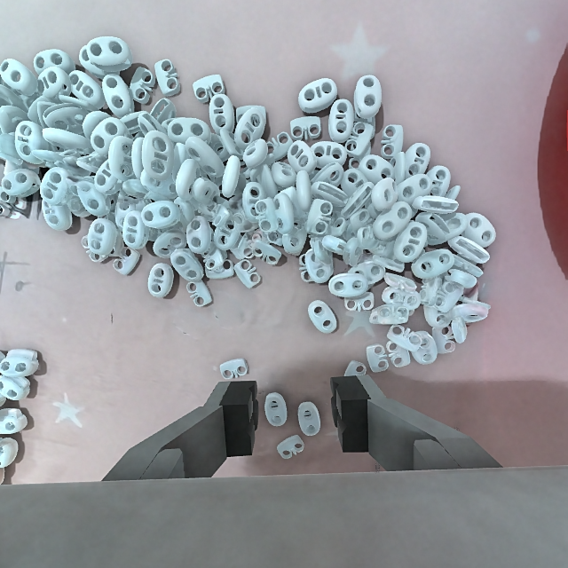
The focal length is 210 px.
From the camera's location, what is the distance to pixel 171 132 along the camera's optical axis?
0.107m

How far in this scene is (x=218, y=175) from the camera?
11.7 cm

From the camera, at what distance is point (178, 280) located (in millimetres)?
137

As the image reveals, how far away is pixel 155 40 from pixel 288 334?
19.5cm

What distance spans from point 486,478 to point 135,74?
213 mm

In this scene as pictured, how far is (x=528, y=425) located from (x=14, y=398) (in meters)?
0.346

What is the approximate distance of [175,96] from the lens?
4.95 inches

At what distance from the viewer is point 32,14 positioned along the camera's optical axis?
0.124 meters

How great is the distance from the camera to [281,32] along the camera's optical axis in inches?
4.72

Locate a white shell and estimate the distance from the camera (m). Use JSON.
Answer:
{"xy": [275, 420], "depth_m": 0.141}

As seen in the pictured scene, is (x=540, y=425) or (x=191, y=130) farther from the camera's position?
(x=540, y=425)

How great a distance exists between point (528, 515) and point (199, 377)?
15.2 centimetres

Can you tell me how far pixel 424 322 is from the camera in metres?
0.132

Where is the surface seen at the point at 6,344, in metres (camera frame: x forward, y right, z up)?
(0.147, -0.196, -0.043)

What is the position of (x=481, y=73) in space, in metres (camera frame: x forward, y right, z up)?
(0.118, 0.112, 0.119)

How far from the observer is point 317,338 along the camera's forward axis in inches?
5.41

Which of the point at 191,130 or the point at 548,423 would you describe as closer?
the point at 191,130

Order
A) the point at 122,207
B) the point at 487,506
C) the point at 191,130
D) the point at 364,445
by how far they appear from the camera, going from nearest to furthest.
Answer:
1. the point at 487,506
2. the point at 364,445
3. the point at 191,130
4. the point at 122,207
